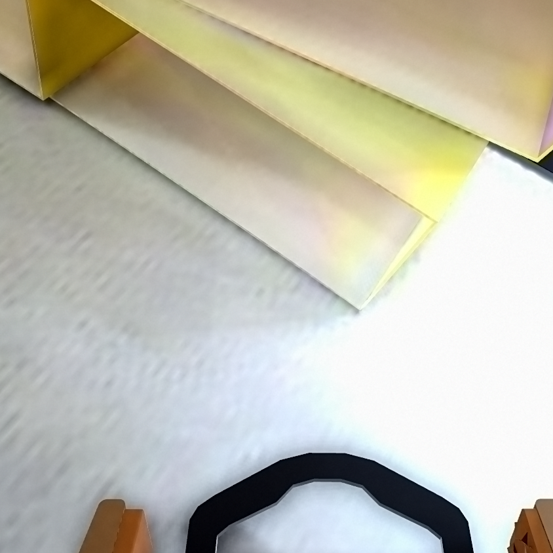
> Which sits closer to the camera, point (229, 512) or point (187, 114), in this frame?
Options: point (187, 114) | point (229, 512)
point (229, 512)
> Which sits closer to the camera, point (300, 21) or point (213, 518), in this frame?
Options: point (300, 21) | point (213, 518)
point (213, 518)
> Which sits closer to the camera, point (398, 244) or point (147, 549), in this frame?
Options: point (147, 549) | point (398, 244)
point (147, 549)
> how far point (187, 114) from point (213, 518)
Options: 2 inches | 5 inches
5 inches
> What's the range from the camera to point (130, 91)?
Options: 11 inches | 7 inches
7 inches
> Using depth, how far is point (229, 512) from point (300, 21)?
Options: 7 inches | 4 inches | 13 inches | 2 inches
4 inches
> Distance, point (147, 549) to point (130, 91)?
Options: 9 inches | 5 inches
5 inches
